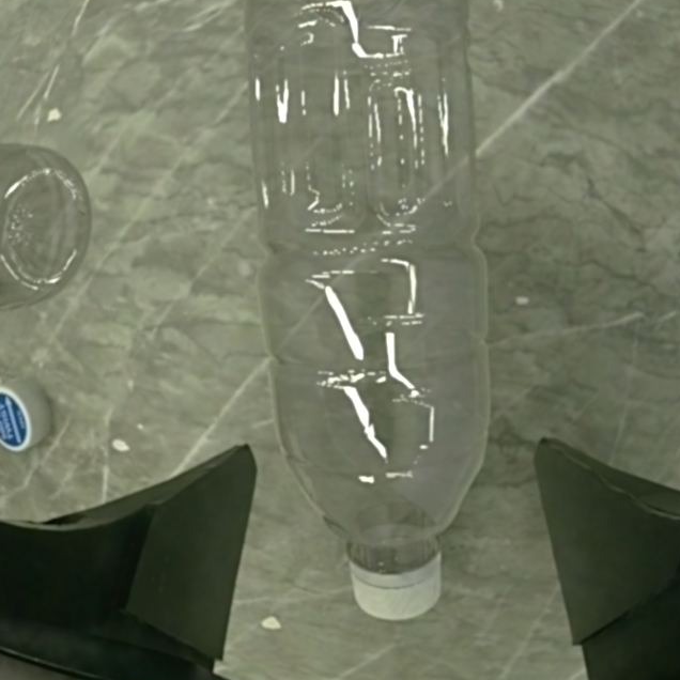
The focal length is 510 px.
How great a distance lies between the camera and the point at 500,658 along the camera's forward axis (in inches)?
7.94

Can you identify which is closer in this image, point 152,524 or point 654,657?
point 654,657

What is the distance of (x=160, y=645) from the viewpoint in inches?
3.52

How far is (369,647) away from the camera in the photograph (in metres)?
0.209

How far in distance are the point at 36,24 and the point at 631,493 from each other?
27.2 centimetres

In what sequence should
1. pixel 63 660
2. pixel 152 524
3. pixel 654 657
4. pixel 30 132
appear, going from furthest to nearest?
pixel 30 132 > pixel 152 524 > pixel 654 657 > pixel 63 660

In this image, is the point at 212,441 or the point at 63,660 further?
the point at 212,441

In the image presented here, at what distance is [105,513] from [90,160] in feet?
0.487

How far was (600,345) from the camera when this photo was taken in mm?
167

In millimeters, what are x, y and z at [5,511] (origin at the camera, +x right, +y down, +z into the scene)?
(-184, 88, 225)

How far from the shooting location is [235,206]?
0.175m

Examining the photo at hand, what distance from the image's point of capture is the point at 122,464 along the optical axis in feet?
0.671

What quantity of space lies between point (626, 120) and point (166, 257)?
17.5 centimetres

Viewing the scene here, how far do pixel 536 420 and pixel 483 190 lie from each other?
0.280 feet

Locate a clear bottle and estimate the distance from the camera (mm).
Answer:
(345, 276), 111 mm

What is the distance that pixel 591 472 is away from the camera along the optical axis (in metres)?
0.095

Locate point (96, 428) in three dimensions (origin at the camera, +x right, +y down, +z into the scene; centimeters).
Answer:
(-10.7, 3.7, 20.3)

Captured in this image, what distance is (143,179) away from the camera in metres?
0.178
